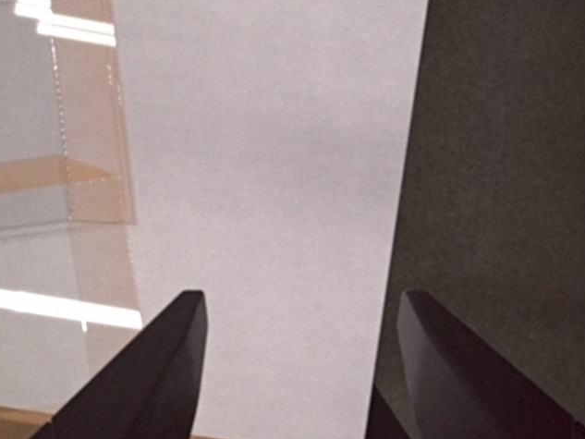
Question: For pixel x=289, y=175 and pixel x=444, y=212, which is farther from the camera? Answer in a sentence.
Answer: That would be pixel x=444, y=212.

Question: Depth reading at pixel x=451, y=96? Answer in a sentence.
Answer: The camera is 1055 millimeters from pixel x=451, y=96.

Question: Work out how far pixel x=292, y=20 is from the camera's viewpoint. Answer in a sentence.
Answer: Its depth is about 345 millimeters.

